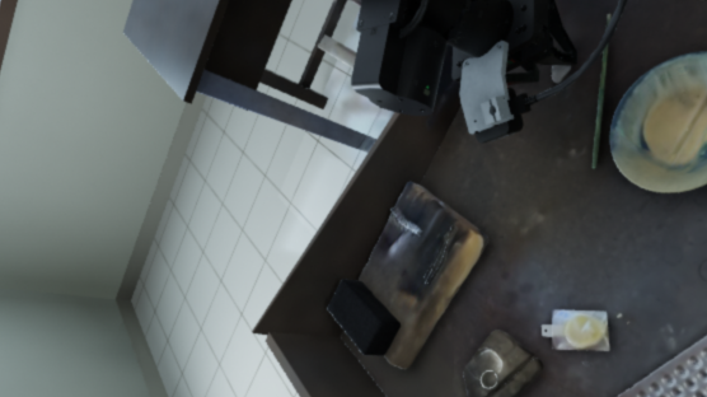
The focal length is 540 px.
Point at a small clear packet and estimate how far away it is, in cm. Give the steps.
Position in the image: (570, 327)
Edges: (541, 329), (607, 331)
Size in the image = √((607 − 541)² + (331 − 329)²) = 66 px
Physical size ≈ 6.8 cm
Distance = focal length × physical size / size in the image = 540 × 6.8 / 66 = 55.6 cm
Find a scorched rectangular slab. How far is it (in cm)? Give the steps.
Position in the image: (429, 247)
Edges: (359, 349), (450, 206)
Size in the image = √((450 − 359)² + (349 − 206)²) = 169 px
Physical size ≈ 20.1 cm
Distance = focal length × physical size / size in the image = 540 × 20.1 / 169 = 64.2 cm
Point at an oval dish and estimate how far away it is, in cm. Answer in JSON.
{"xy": [664, 112], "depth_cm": 49.6}
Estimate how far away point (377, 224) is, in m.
0.722
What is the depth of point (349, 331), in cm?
67.3
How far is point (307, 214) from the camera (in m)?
2.353
